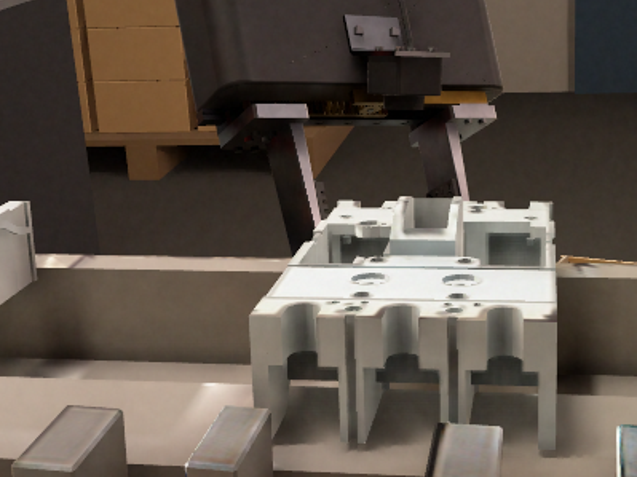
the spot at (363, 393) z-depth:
11.6 inches
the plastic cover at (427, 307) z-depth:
11.7 inches
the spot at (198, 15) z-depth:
19.8 inches
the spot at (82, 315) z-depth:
17.3 inches
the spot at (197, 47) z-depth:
19.9 inches
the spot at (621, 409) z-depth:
12.3 inches
